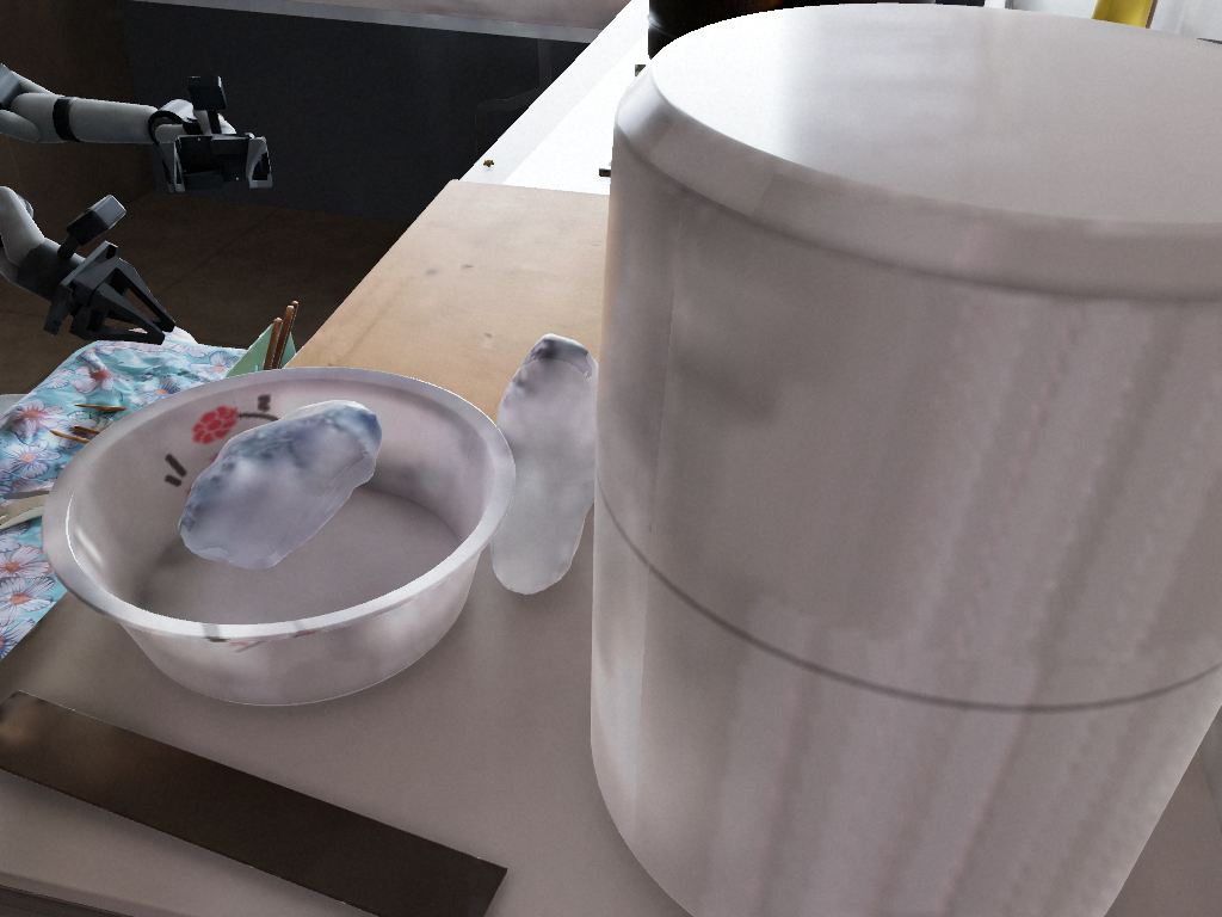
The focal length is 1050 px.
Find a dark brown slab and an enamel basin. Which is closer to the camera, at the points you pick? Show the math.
Dark brown slab: pixel (407, 862), depth ≈ 44.0 cm
Enamel basin: pixel (381, 523), depth ≈ 62.0 cm
Depths: 44.0 < 62.0
Closer to the camera: dark brown slab
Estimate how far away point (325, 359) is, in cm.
74.7
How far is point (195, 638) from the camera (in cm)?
44.3
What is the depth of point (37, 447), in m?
1.21
